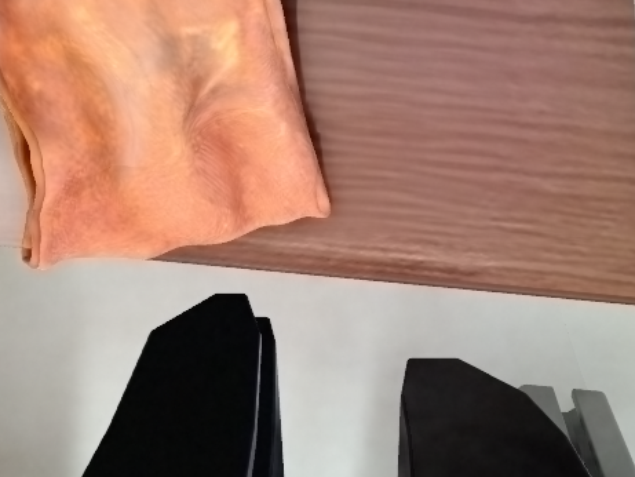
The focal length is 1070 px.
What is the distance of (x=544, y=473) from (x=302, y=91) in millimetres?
271

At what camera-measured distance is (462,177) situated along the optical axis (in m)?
0.350

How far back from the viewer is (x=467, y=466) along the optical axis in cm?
8.0

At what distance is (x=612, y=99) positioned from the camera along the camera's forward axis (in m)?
0.338

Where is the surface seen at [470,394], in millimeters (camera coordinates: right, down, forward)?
(13, 14, 91)

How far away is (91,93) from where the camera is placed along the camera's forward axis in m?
0.330

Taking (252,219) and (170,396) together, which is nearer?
(170,396)

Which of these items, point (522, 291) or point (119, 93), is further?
point (522, 291)

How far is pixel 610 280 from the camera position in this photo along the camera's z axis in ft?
1.181

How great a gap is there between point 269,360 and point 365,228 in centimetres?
26.6

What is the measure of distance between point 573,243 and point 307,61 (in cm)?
10.7

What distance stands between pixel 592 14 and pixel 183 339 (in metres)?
0.267

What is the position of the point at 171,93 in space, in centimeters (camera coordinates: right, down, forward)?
(-4.2, -4.2, 31.4)

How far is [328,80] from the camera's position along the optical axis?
1.117 feet

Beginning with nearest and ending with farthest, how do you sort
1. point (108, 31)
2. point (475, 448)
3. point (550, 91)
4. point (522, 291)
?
point (475, 448) < point (108, 31) < point (550, 91) < point (522, 291)

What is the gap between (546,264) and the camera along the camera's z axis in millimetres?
359

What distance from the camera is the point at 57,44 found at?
326mm
